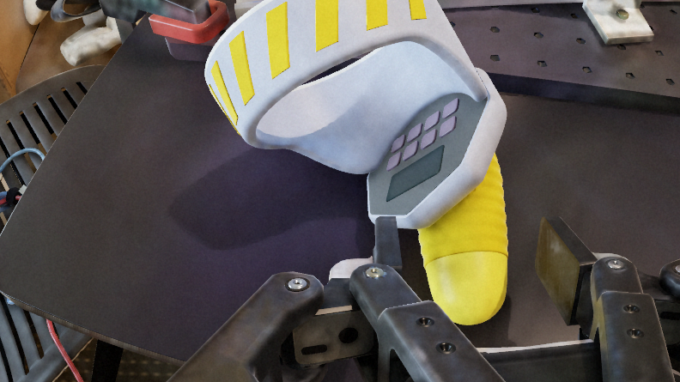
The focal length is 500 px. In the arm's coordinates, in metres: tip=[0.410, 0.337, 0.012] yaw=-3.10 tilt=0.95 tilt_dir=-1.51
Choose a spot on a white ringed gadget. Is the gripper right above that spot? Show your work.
White ringed gadget: at (396, 97)
Where the gripper would land: (457, 275)
Error right in the image ≈ -0.024 m
Error up in the image ≈ 0.067 m
Image right, in the arm's axes = (cos(yaw), sin(yaw)) = (cos(-3.10), sin(-3.10)) = (-0.999, -0.042)
Image up, in the arm's axes = (-sin(yaw), cos(yaw)) = (0.042, -0.999)
Move = error right · image right + error up · image up = -0.024 · (-0.999, -0.042) + 0.067 · (0.042, -0.999) = (0.027, -0.066) m
New position = tip + move = (0.410, 0.337) + (0.027, -0.066) = (0.437, 0.271) m
Distance to move = √(0.027² + (-0.066)²) = 0.071 m
Lined up (within 0.02 m)? 0.071 ≥ 0.02, so no
